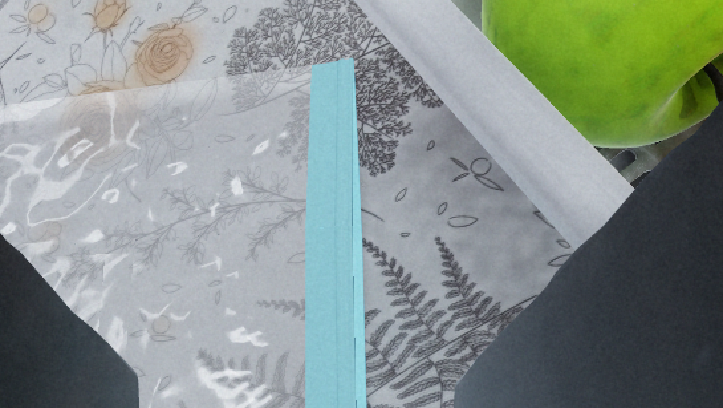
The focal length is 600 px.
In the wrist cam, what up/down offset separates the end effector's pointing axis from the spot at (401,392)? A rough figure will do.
down: 0.06 meters

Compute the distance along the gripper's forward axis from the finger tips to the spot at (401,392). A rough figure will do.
0.11 meters

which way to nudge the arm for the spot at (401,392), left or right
right

